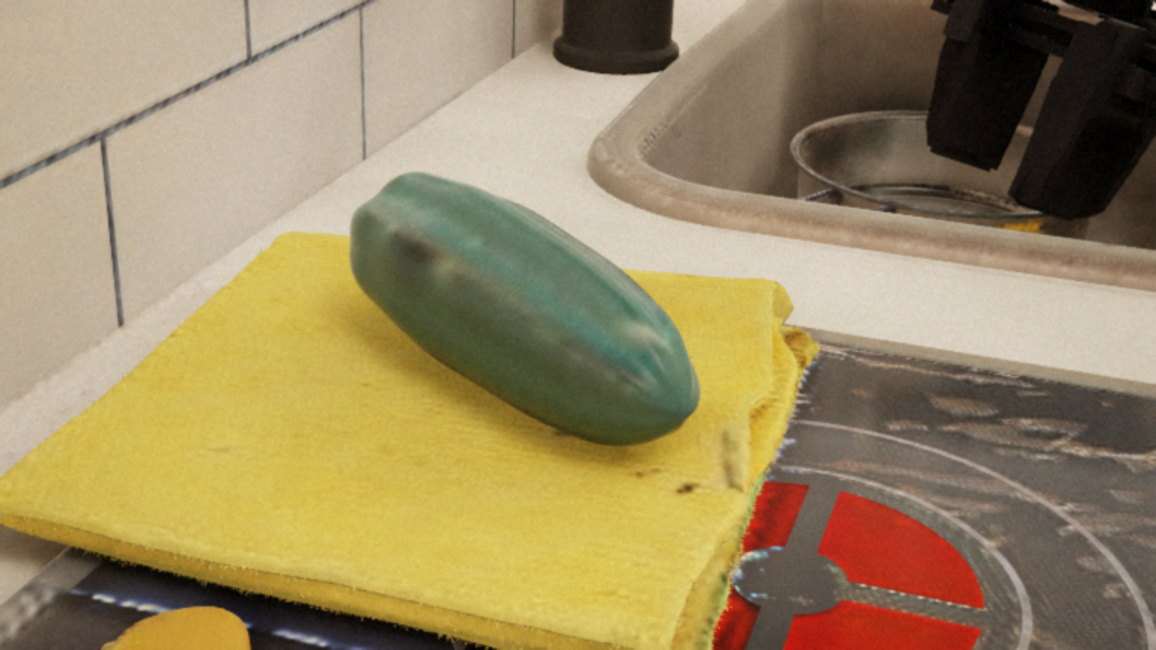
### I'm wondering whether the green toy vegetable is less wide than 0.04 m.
Yes

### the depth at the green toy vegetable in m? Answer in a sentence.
I'd estimate 0.210 m.

